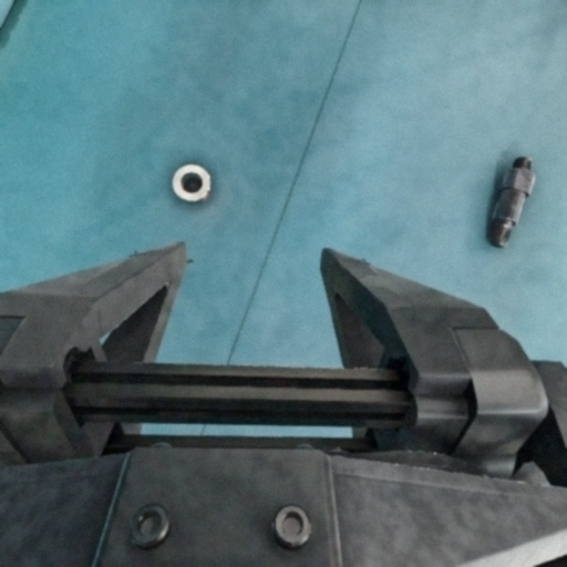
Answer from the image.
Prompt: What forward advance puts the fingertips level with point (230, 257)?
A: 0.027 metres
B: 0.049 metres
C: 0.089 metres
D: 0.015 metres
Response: C

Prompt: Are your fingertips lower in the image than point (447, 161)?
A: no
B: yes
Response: B

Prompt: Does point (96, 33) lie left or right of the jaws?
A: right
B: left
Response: B

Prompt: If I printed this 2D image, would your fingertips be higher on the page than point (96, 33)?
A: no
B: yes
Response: A

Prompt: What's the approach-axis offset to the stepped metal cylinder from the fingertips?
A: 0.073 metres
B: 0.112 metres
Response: B

